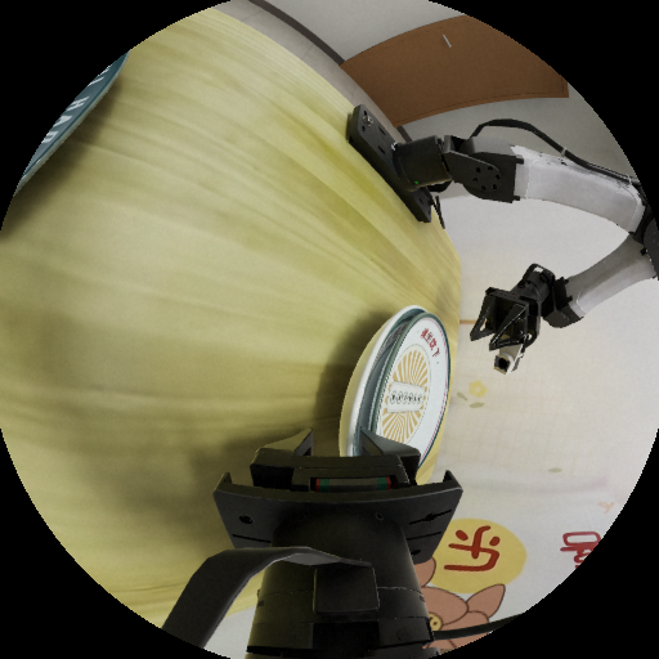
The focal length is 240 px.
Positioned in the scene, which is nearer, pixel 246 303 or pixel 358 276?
pixel 246 303

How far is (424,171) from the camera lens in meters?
0.220

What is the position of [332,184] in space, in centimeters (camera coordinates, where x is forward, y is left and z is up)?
(18.1, -0.3, 12.7)

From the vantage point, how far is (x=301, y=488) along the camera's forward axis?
7.6 cm

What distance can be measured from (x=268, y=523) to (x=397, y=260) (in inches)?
10.91

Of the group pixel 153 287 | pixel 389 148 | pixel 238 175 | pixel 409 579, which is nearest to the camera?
pixel 409 579

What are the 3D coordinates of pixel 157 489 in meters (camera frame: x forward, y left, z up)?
(0.087, 0.097, -0.090)

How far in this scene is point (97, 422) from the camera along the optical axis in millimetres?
68

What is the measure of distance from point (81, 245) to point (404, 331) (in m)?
0.213

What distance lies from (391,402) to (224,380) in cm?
15.2

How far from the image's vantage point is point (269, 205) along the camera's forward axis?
0.453 ft

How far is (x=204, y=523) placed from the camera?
0.104 m

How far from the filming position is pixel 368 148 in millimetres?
197

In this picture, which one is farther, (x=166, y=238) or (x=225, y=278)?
(x=225, y=278)

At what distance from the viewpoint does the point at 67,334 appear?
0.059 m

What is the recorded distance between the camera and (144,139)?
7.0 centimetres

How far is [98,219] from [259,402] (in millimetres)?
140
